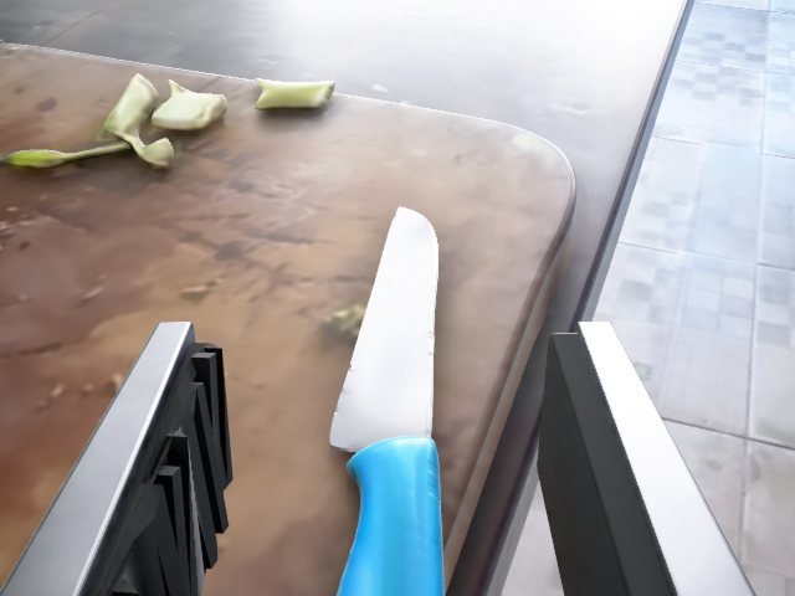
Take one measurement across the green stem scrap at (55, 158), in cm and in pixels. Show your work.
True span ≈ 3.7 cm
Endpoints: (5, 163), (121, 152)
Apparent span = √((121 - 5)² + (163 - 152)²) = 117 px
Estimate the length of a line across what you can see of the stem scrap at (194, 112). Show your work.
True span ≈ 2.1 cm
Endpoints: (162, 103), (218, 119)
Apparent span = √((218 - 162)² + (119 - 103)²) = 58 px
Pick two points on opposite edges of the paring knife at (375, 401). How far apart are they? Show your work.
True span ≈ 2.2 cm
Endpoints: (338, 402), (432, 400)
Apparent span = √((432 - 338)² + (402 - 400)²) = 94 px
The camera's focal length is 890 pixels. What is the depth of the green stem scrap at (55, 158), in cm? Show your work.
Distance from the camera = focal length × true span / apparent span = 890 × 3.7 / 117 = 28.1 cm
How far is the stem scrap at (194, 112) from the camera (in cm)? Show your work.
Distance from the camera = focal length × true span / apparent span = 890 × 2.1 / 58 = 32.2 cm
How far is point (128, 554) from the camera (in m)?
0.07
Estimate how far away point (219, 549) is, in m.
0.18
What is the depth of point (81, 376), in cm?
21.5
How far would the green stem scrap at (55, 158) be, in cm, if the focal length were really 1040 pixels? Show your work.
Distance from the camera = focal length × true span / apparent span = 1040 × 3.7 / 117 = 32.9 cm
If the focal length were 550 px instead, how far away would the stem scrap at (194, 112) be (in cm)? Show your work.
Distance from the camera = focal length × true span / apparent span = 550 × 2.1 / 58 = 19.9 cm
